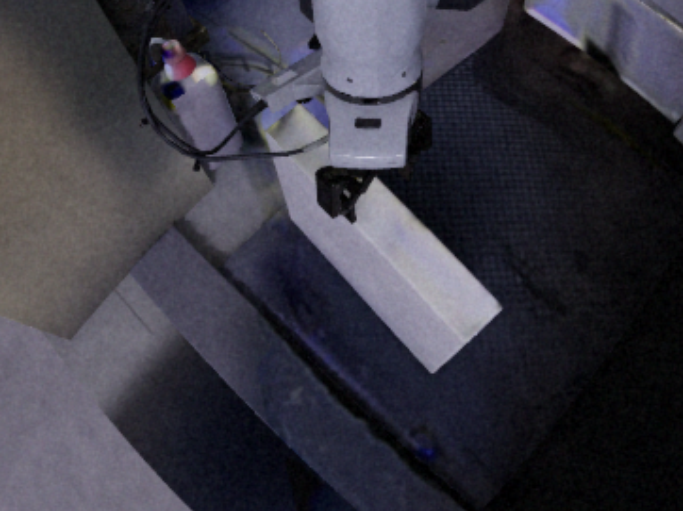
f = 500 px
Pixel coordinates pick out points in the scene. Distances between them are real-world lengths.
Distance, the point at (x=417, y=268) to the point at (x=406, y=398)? Around 33.6 cm
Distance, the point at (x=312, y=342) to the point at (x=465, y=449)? Around 33.2 cm
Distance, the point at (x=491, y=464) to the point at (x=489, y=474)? Around 1.7 cm
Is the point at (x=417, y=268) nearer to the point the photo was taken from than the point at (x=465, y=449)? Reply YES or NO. YES
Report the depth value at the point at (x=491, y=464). Around 78.2 cm
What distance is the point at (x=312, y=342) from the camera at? Around 87.7 cm
